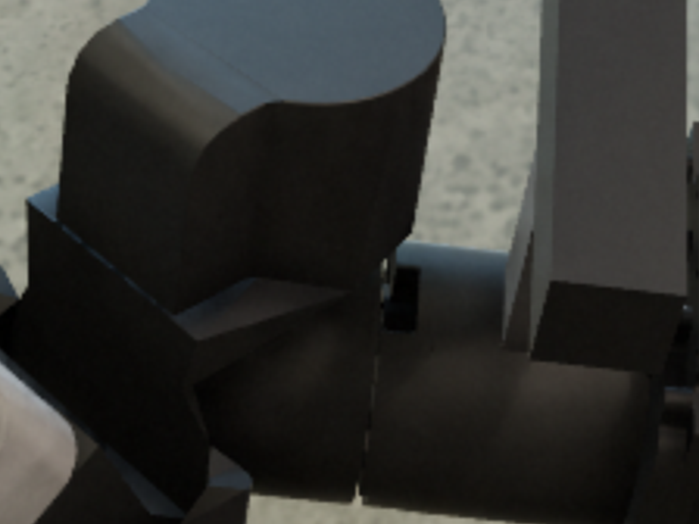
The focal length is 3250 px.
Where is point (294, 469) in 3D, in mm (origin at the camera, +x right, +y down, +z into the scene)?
(-11, 42, 664)

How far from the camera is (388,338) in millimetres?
657

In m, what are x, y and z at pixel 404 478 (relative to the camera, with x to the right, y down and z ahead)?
(0.011, 0.044, 0.664)

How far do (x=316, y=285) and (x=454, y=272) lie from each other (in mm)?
44

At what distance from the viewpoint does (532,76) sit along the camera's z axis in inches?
67.60

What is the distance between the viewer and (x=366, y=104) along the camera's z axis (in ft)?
1.982

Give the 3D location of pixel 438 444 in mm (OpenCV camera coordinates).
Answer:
(18, 37, 659)

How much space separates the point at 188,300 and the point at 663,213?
0.093m

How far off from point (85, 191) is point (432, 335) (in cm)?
8.0

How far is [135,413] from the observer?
644 millimetres

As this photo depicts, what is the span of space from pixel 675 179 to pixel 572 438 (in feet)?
0.266

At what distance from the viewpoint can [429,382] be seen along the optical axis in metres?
0.656

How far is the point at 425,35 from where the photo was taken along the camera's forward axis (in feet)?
2.034

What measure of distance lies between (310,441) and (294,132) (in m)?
0.081

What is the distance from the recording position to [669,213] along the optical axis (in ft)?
1.944

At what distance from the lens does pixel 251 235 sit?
62.1 cm

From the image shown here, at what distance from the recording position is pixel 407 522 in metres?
1.577
